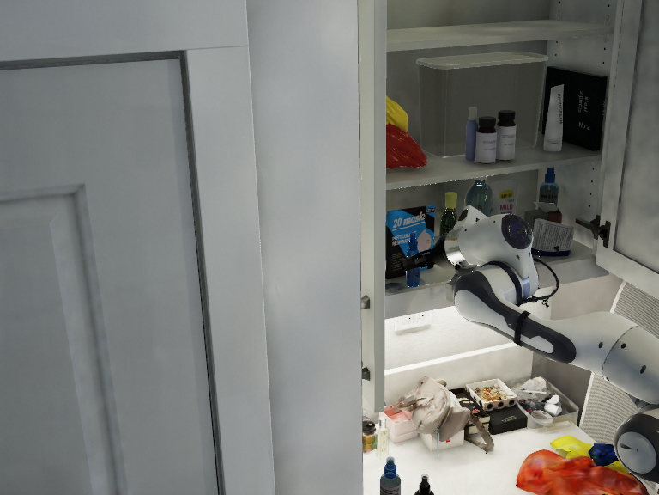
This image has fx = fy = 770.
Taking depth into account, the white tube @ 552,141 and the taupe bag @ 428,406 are 0.7 m apart.
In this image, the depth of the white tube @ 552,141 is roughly 1.8 m.
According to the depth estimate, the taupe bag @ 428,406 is 2.0 m from the camera.
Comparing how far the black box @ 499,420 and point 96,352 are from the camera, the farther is the black box @ 499,420.
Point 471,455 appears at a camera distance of 2.0 m.
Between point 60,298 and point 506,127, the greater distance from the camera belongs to point 506,127.
